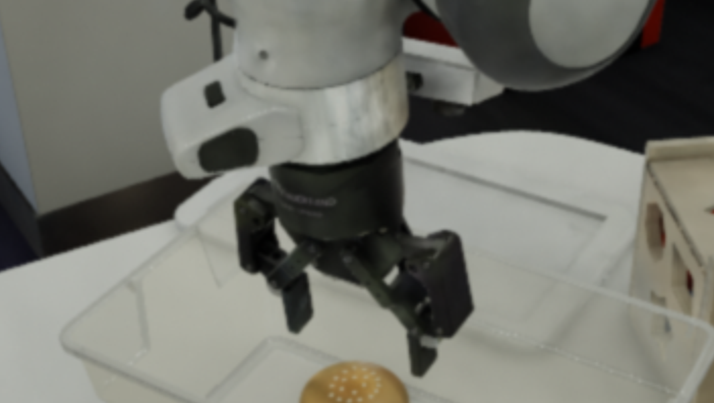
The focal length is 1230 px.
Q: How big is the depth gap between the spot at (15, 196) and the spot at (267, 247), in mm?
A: 1502 millimeters
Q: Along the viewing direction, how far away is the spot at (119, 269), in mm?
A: 953 millimeters
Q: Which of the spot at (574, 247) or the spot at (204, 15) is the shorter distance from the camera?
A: the spot at (574, 247)
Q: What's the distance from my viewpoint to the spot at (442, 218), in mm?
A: 988 millimeters
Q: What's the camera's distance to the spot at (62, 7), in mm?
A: 2023 millimeters
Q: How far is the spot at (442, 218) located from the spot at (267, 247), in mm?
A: 250 millimeters
